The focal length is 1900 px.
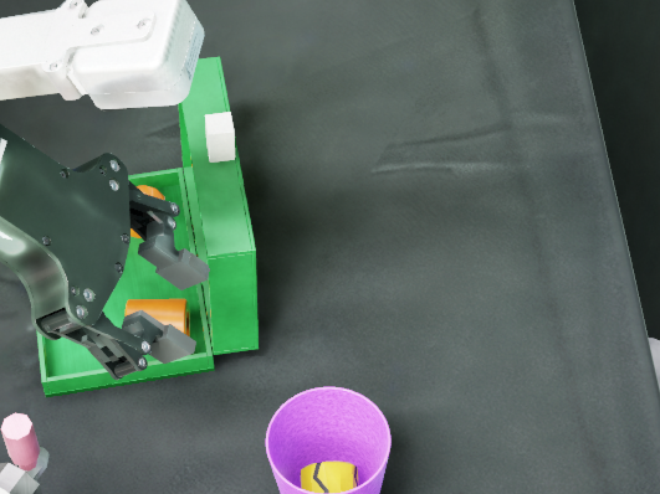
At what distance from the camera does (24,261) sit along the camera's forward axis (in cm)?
84.2

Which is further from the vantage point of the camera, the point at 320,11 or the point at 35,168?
the point at 320,11

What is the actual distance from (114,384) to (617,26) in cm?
73.4

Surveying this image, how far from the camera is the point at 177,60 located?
72.4cm

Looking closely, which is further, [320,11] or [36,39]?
[320,11]

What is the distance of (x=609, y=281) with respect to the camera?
43.65 inches

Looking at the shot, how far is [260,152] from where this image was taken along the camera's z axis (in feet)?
3.842

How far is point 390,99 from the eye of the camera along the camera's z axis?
1.193m

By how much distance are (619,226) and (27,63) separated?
0.494m

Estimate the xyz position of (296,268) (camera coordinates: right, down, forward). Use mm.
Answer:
(-20, 13, 1120)

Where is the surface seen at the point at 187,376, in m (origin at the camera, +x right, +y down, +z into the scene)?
(-0.081, 0.074, 1.078)

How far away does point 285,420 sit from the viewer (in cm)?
97.7

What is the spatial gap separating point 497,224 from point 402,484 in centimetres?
18.5

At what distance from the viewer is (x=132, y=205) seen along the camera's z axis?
0.893 meters

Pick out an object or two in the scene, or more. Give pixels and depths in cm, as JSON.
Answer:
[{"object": "linchpin", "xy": [21, 437], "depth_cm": 89.5}]

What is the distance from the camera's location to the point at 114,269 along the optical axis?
2.824ft

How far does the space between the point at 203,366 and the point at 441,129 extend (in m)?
0.225

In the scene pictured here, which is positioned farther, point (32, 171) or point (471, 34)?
point (471, 34)
